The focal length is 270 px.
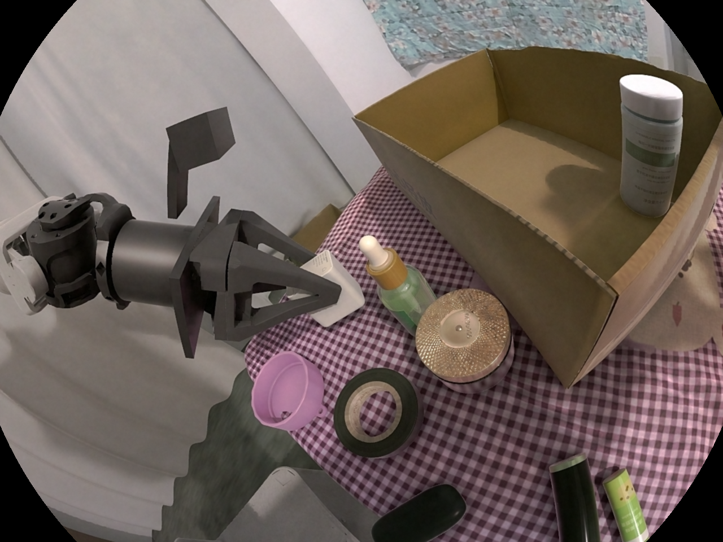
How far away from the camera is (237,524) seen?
32.9cm

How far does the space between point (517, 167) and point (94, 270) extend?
0.391 metres

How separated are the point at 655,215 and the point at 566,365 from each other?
0.511 ft

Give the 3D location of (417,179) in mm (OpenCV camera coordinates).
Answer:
(40, -66, 185)

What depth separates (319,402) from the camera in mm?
196

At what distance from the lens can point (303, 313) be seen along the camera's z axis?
7.11 inches

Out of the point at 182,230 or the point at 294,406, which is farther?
the point at 294,406

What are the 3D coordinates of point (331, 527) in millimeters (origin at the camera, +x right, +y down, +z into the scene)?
(-45, 386, 276)

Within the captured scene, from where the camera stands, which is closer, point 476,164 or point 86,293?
point 86,293

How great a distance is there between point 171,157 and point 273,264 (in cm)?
8.4

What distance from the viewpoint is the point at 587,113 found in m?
0.169

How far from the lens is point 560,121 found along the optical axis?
214mm

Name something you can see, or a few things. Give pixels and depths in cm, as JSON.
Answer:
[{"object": "pink plastic container", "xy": [295, 388], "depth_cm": 22.1}, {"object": "white supplement bottle", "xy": [649, 166], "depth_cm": 9.8}, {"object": "black tape roll", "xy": [350, 410], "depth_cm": 17.1}, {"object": "black case", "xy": [409, 524], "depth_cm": 10.1}, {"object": "black cosmetic tube", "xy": [570, 476], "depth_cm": 7.2}]

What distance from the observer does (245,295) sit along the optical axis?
0.153 metres

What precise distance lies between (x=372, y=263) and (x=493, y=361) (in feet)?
0.268

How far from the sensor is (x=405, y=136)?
294mm

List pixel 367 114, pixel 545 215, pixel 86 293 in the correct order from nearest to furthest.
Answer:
pixel 86 293
pixel 545 215
pixel 367 114

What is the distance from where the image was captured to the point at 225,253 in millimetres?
134
